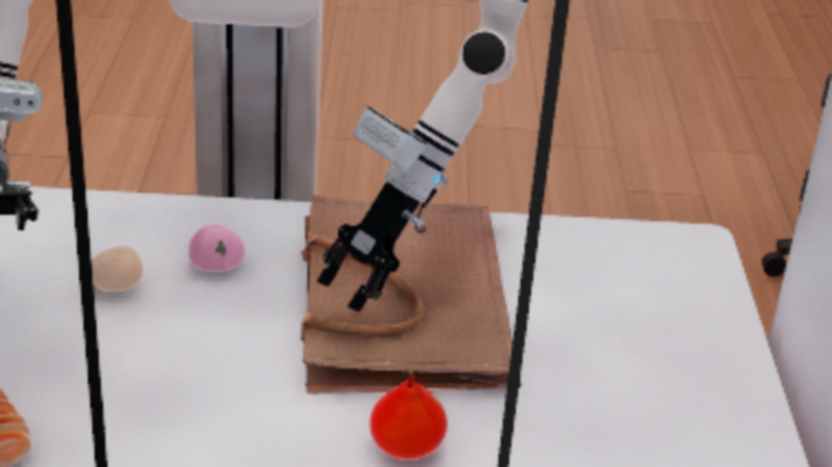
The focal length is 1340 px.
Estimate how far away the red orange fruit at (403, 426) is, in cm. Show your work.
Real size ≈ 8.4 cm
Opposite edges: (380, 449), (436, 396)
Apparent size = √((436 - 380)² + (449 - 396)²) = 77 px
Depth = focal length × real size / apparent size = 1340 × 8.4 / 77 = 146.2 cm
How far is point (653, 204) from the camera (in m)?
3.356
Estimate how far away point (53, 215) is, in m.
1.857
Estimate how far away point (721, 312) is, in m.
1.777
